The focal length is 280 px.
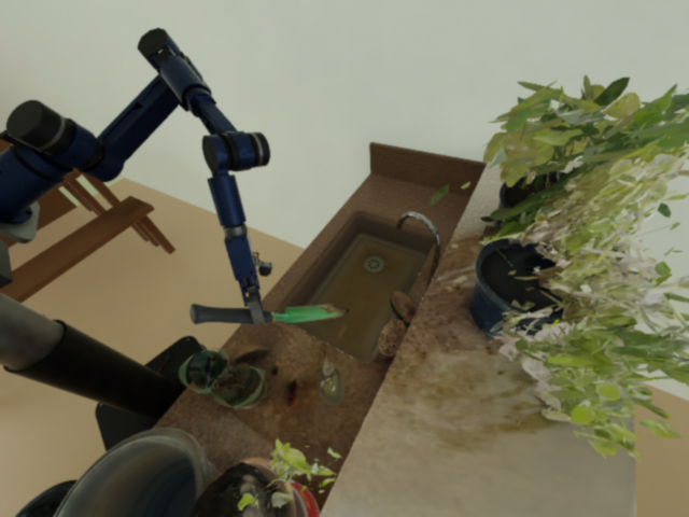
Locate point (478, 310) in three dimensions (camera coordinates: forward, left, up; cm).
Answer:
(55.7, -26.6, -10.4)

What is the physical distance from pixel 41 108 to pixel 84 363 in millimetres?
729

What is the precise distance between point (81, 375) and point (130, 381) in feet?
0.596

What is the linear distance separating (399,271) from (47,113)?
1020 mm

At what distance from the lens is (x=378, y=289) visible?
3.487ft

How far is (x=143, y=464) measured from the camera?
550 mm

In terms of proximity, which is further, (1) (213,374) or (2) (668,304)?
(1) (213,374)

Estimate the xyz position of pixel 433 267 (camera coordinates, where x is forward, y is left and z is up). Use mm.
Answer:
(796, -252, -26)

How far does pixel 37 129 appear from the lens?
0.521m

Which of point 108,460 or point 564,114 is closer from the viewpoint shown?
point 564,114

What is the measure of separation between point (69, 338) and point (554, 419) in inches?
47.50

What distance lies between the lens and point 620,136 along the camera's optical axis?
479 mm

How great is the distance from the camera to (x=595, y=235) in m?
0.400

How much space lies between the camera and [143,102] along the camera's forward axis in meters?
0.662

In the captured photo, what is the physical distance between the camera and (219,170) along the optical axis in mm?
489

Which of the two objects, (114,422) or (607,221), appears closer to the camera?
(607,221)

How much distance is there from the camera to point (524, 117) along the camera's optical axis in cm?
53.7
